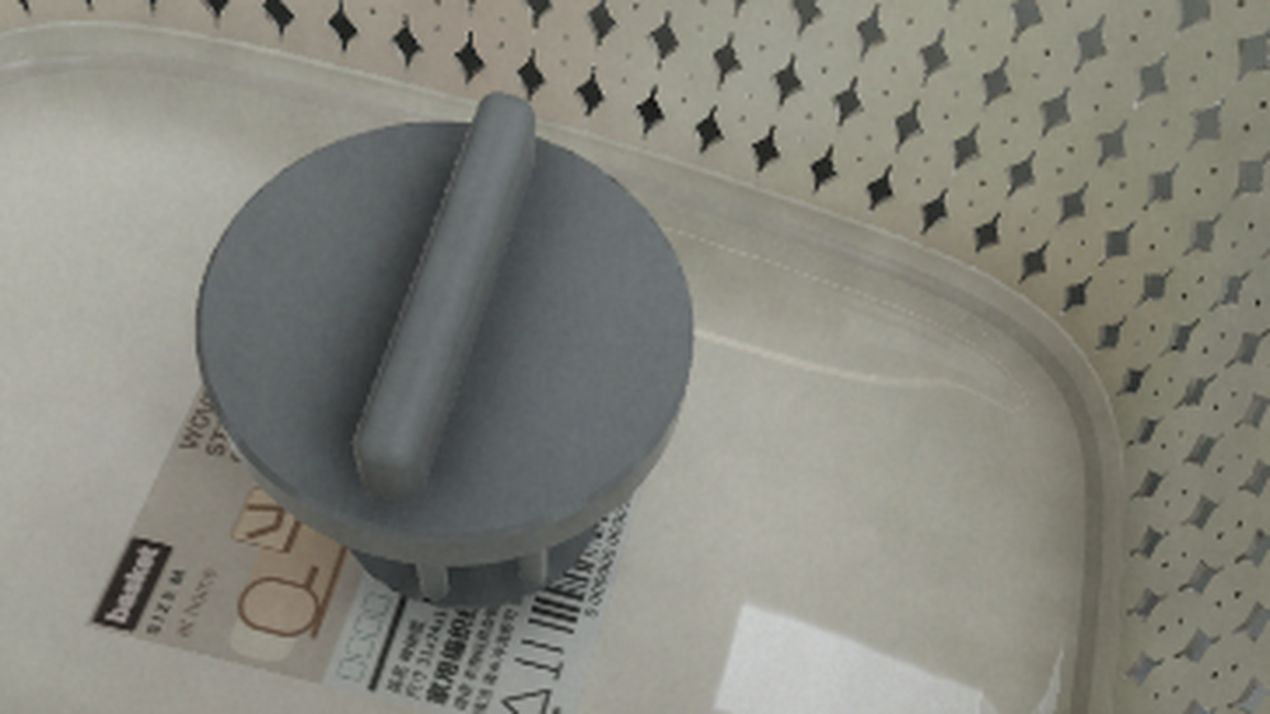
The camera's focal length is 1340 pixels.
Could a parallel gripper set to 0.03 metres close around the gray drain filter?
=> no
